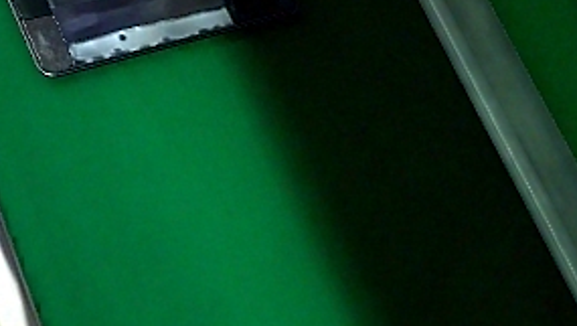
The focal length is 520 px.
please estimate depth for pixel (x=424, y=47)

37.4 centimeters

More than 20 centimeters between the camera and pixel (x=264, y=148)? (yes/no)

yes

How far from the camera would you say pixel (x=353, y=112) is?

32.9 centimeters

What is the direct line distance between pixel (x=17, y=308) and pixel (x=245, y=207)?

12.3 centimeters

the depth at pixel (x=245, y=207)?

27.6 centimeters

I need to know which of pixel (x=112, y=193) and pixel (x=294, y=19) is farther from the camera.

pixel (x=294, y=19)

